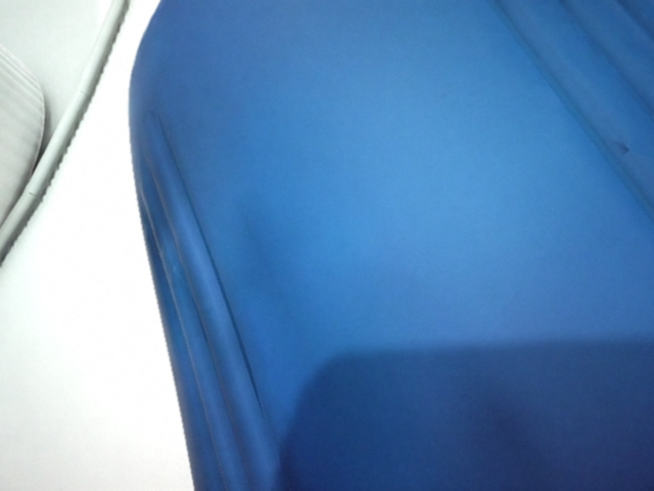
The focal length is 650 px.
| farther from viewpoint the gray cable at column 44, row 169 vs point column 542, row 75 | gray cable at column 44, row 169 |
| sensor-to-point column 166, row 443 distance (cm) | 19.5 |
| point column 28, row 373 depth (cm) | 24.4 |
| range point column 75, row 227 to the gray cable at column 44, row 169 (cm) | 4.3 |
